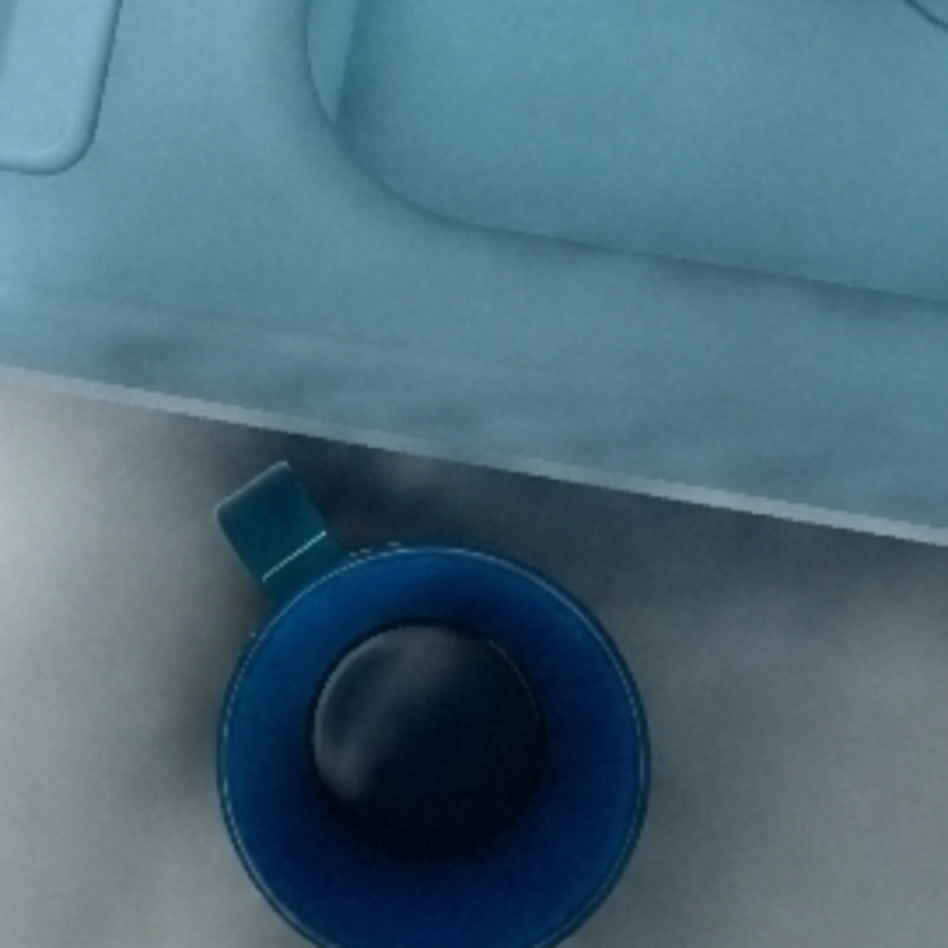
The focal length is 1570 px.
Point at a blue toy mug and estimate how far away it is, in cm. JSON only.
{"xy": [355, 725], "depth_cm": 25.1}
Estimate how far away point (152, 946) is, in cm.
25.2
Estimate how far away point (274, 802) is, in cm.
23.8
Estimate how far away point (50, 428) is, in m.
0.263
